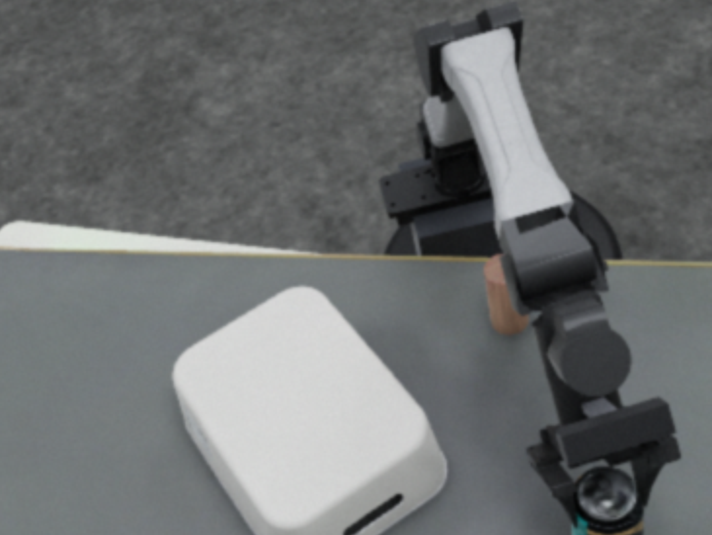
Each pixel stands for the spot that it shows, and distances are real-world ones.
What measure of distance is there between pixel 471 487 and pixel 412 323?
23.2 cm

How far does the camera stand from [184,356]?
1296 mm

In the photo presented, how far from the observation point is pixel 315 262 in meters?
1.48

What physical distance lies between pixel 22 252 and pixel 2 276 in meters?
0.04

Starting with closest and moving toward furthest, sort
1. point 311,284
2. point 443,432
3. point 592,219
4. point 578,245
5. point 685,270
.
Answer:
point 578,245
point 443,432
point 685,270
point 311,284
point 592,219

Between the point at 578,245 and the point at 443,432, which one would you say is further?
the point at 443,432

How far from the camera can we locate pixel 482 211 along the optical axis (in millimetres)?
1484

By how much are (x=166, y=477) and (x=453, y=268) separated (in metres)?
0.42

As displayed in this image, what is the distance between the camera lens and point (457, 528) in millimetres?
1203

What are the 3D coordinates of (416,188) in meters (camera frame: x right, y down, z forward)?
(0.078, -0.101, 1.506)

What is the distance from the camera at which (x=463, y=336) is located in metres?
1.36

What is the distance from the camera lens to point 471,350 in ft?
4.41

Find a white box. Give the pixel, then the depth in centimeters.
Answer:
[301, 389], 123.7 centimeters

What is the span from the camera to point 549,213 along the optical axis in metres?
1.01

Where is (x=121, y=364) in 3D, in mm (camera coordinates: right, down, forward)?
(-283, 117, 1423)

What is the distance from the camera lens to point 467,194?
148.4 centimetres

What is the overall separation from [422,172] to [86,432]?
531 mm

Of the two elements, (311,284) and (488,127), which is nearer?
(488,127)
